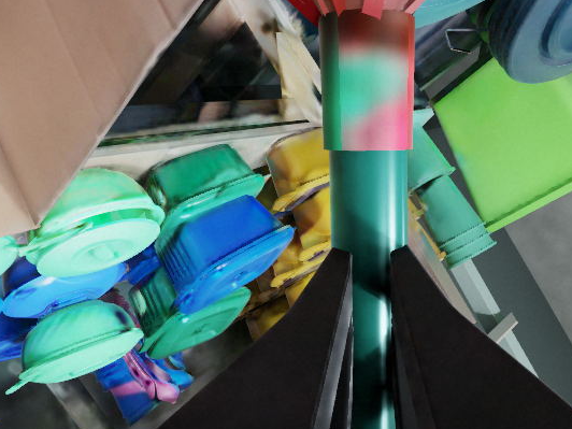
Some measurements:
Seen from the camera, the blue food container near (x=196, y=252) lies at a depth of 959 mm.
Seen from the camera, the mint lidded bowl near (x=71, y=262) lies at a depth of 902 mm.
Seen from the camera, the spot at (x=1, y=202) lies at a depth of 657 mm.
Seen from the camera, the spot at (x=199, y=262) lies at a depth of 954 mm.
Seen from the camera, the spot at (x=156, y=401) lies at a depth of 1343 mm.
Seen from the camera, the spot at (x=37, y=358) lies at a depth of 983 mm.
